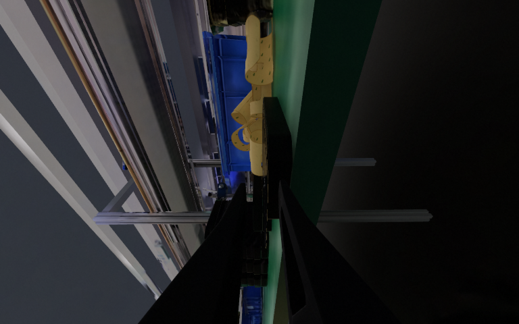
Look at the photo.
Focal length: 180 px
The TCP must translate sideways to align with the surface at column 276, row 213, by 14 mm right.
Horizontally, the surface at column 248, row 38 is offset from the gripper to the left.
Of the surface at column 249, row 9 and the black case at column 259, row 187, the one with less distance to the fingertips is the black case at column 259, row 187.
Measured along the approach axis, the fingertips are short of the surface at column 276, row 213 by 13 mm.
